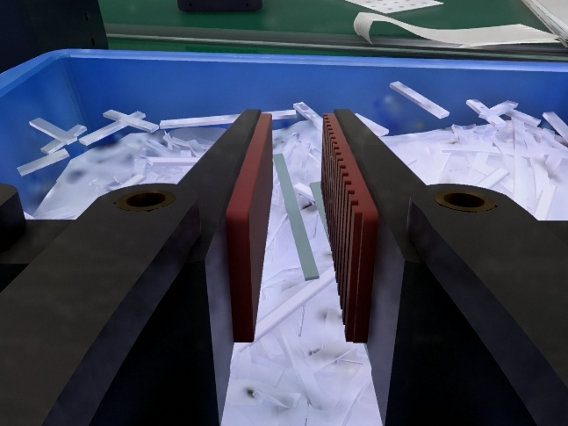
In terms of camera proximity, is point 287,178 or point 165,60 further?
point 165,60

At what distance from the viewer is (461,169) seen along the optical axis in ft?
0.542

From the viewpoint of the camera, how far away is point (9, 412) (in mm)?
21

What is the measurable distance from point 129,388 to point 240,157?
42 millimetres

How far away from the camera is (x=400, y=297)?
4.5 centimetres

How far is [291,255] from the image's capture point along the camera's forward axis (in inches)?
5.61

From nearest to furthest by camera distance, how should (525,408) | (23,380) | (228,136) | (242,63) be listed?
(23,380)
(525,408)
(228,136)
(242,63)

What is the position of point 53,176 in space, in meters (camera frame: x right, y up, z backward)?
(-0.097, 0.015, -0.187)

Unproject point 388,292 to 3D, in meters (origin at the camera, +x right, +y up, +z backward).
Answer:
(0.012, -0.009, -0.051)

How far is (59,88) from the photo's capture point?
0.634 ft

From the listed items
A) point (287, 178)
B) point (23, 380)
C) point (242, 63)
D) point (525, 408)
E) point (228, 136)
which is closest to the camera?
point (23, 380)

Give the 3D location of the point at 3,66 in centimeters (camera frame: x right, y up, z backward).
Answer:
(-18.9, 9.9, -30.2)

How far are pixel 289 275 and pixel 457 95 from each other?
0.111 metres

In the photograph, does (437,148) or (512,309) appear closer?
(512,309)

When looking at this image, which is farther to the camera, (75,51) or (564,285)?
(75,51)

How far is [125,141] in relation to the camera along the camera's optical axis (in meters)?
0.202

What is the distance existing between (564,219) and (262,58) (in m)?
0.129

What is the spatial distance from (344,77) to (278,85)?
0.028m

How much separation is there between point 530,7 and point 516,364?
0.678 meters

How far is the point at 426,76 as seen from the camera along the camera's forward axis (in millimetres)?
184

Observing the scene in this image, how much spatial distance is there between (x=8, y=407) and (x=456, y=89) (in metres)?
0.195

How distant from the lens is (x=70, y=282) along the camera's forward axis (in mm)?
32

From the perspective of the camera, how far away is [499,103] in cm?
18.7
